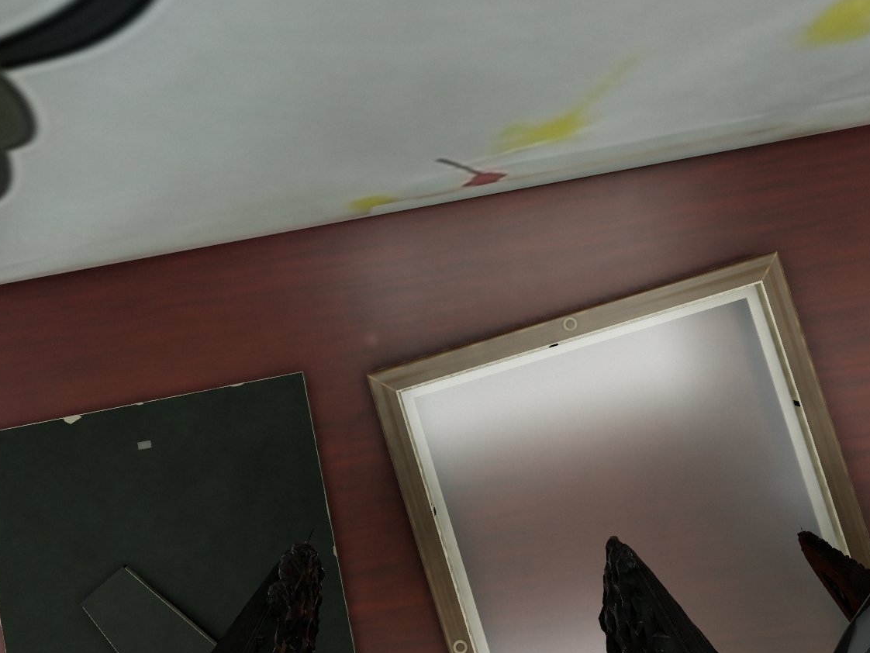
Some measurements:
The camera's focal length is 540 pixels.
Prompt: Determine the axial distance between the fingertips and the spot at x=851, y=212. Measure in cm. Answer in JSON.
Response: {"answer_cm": 23.1}

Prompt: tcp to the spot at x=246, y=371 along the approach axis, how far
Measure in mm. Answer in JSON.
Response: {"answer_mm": 188}

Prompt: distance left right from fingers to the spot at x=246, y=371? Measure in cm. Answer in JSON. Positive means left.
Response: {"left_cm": 12.1}

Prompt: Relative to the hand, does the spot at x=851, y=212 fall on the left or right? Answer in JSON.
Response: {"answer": "right"}

